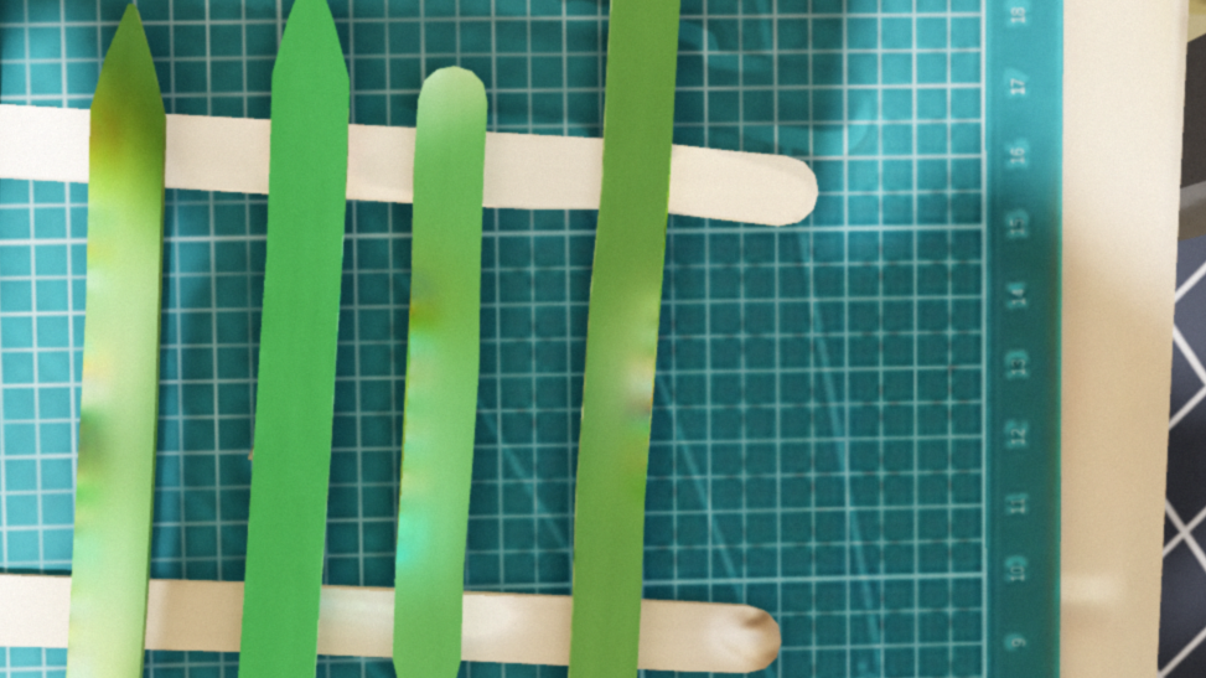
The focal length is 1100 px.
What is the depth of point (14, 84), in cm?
15.2
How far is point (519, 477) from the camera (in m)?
0.16
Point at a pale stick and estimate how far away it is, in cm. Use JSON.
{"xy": [741, 192], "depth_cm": 15.3}
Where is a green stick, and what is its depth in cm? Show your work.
Location: (300, 329)
Edge pixels: (260, 341), (337, 345)
Apparent span = sqrt((337 - 260)^2 + (345 - 341)^2) = 77 px
Actual span ≈ 1.0 cm
Depth = focal length * actual span / apparent span = 1100 * 1.0 / 77 = 14.3 cm
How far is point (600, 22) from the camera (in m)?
0.15
